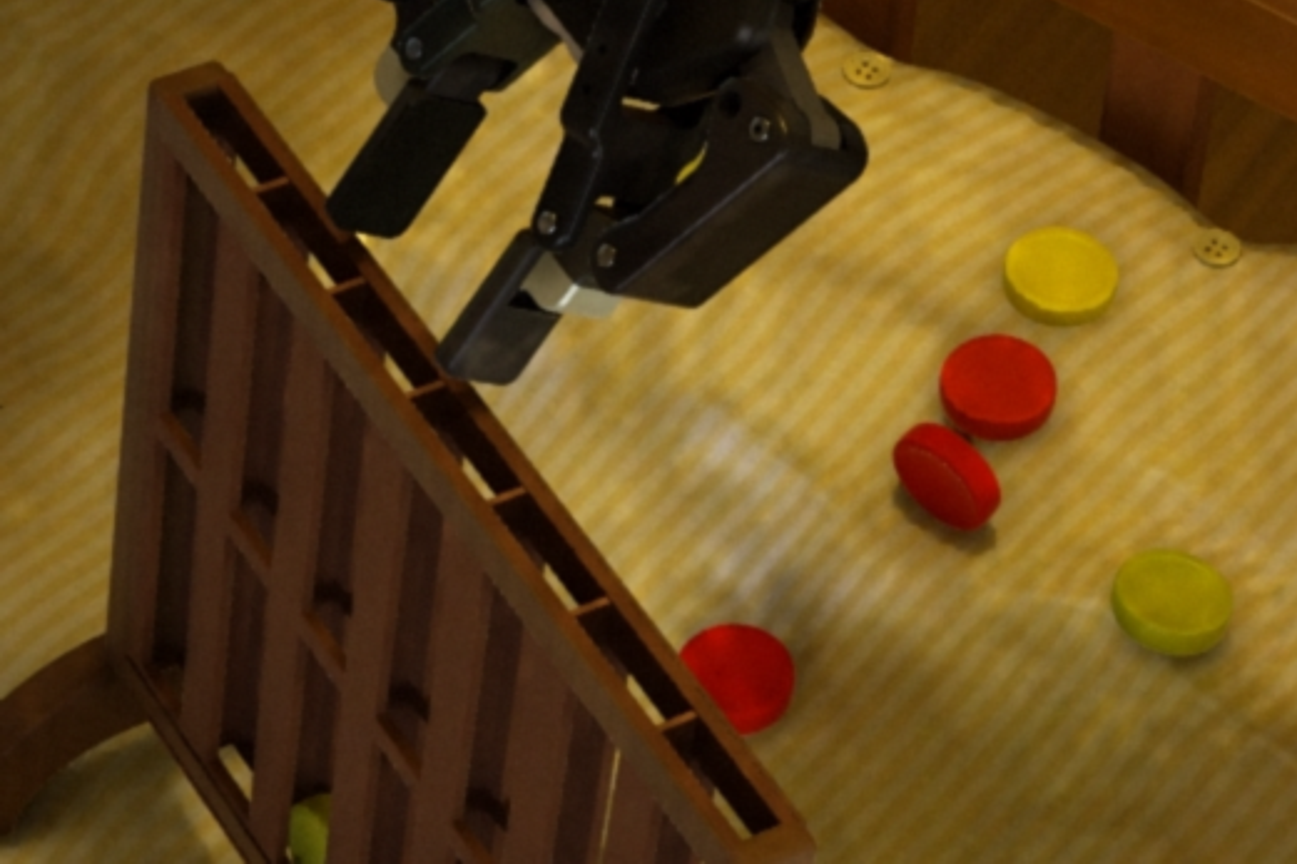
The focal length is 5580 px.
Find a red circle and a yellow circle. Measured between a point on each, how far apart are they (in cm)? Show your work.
Red circle: pixel (929, 459), depth: about 147.7 cm
Yellow circle: pixel (1168, 608), depth: about 145.6 cm
Offset in the image plane: about 7.3 cm
Depth offset = 147.7 - 145.6 = 2.1 cm
Straight-line distance = sqrt(offset in the image plane^2 + depth offset^2) = sqrt(7.3^2 + 2.1^2) = 7.6 cm
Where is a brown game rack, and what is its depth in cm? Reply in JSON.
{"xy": [272, 626], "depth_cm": 130.0}
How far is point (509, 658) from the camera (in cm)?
122.1
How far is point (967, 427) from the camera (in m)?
1.51
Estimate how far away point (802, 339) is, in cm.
152.9
